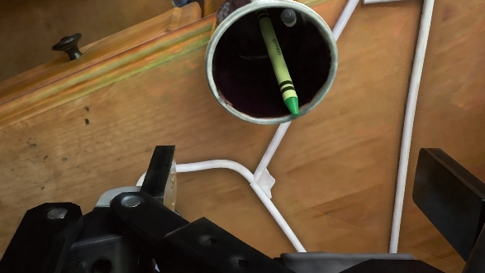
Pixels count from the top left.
Q: Teleop question: on the wrist feed, do I drive up or down to aim at the white hanger at (397, 214)? Reply in plain English.
A: In the camera picture, the jaws need to travel toward the white hanger at (397, 214) by going down.
Q: Before grasping pixel (211, 205), what lateral and vertical alignment move is needed? Reply in plain English.
A: Lining up the fingers on pixel (211, 205) means moving them 0.027 m left and 0.136 m down.
Q: Which direction along the image's vertical axis must the gripper shift to point at the green crayon at (272, 41)? Reply in plain English.
A: In the camera picture, the vertical way to aim at the green crayon at (272, 41) is up.
Q: If the jaws kept going straight ahead, would they pass within 0.03 m of pixel (170, 11)?
A: no
Q: distance gripper fingertips→pixel (448, 84)? Reply in plain English.
A: From the fingertips, the distance to pixel (448, 84) comes to 0.237 m.
Q: How far must the end effector move forward until its tips are level with the white hanger at (397, 214)? Reply in plain English.
A: Only counting the approach direction, the white hanger at (397, 214) is forward of the fingertip plane by 0.188 m.
